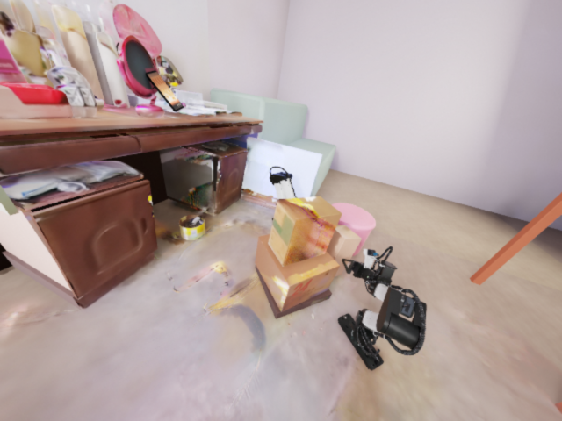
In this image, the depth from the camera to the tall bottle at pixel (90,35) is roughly 753 millimeters.
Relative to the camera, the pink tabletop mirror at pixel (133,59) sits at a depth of 690 millimeters.
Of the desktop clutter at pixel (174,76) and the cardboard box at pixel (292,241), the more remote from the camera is the desktop clutter.
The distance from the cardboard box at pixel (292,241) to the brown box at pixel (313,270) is 185 millimeters.
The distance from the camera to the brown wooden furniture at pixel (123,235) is 703 millimeters.
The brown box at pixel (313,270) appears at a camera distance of 757 millimeters.
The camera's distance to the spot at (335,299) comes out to 919 millimeters.
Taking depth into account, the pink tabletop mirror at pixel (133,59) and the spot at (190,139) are 321 millimeters apart.
